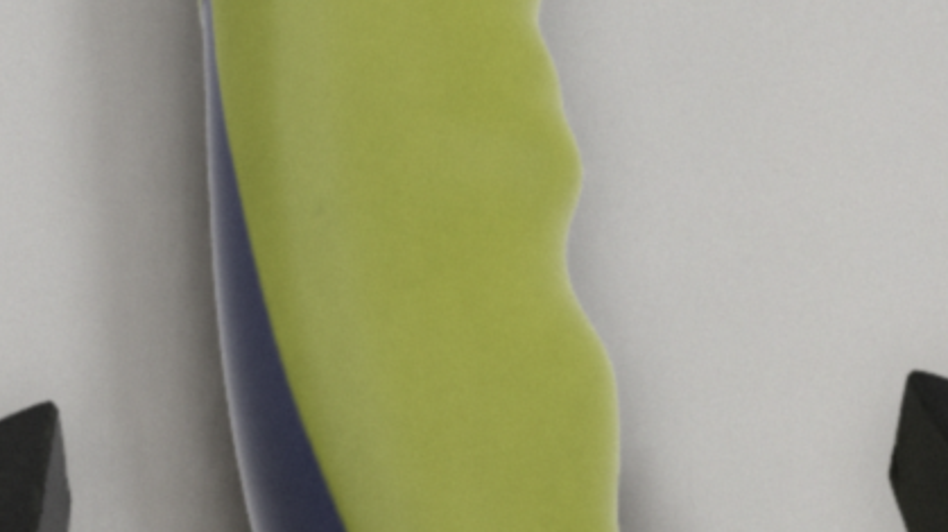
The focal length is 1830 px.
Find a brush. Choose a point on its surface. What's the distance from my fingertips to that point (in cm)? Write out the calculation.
Where the fingertips would meet: pixel (483, 458), depth ≈ 12.2 cm
Brush: pixel (485, 438), depth ≈ 12.1 cm
Forward = object depth - fingertip depth = 12.1 - 12.2 = -0.1 cm
Right of the fingertips ≈ 0.0 cm
Down from the fingertips ≈ -0.2 cm
Total distance = √(forward² + right² + down²) = √((-0.1)² + 0.0² + (-0.2)²) = 0.2 cm
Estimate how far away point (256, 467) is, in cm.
12.8
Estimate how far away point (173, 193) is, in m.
0.16
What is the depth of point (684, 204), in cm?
16.2
